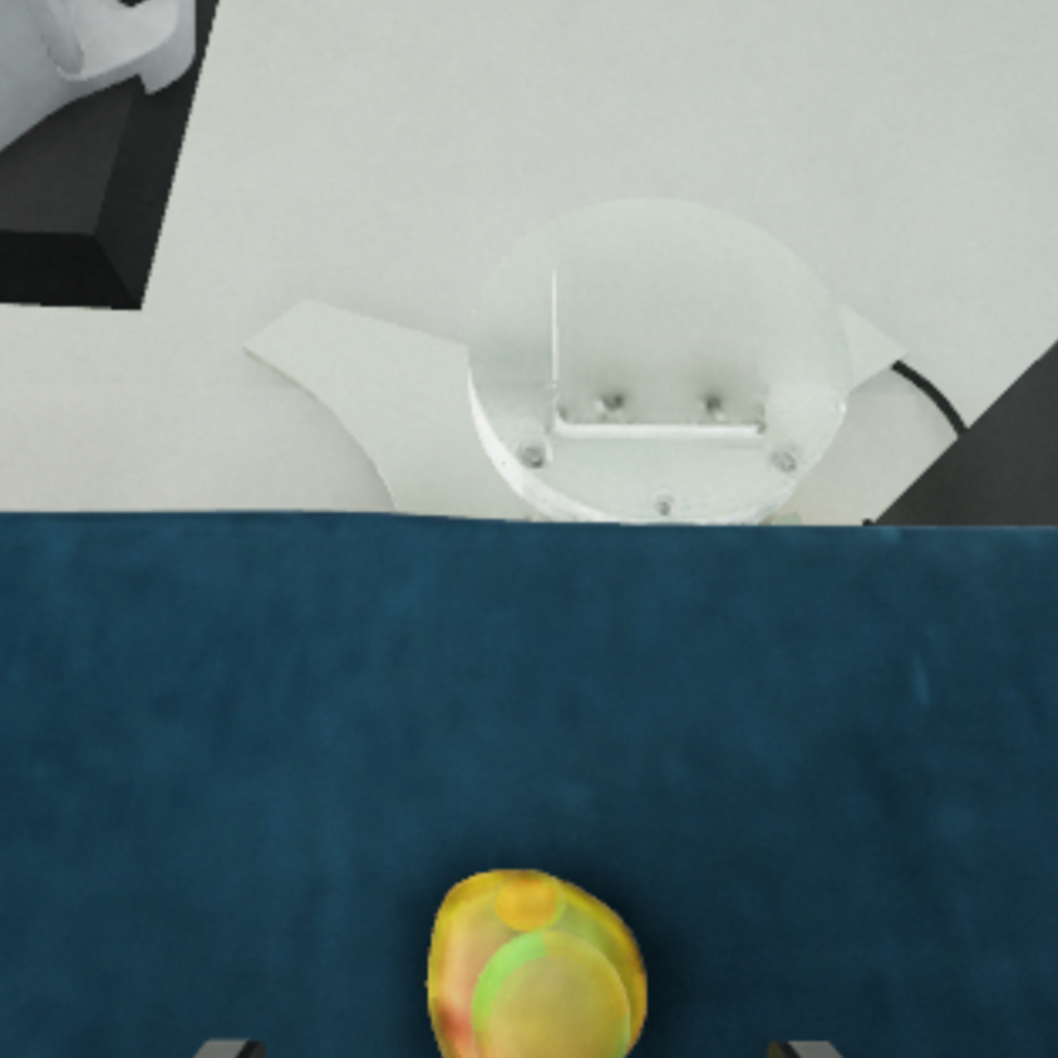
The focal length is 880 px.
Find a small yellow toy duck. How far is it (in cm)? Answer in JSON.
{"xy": [530, 1022], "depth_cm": 12.2}
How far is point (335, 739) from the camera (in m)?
0.176
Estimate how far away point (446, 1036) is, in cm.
14.1
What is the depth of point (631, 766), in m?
0.174
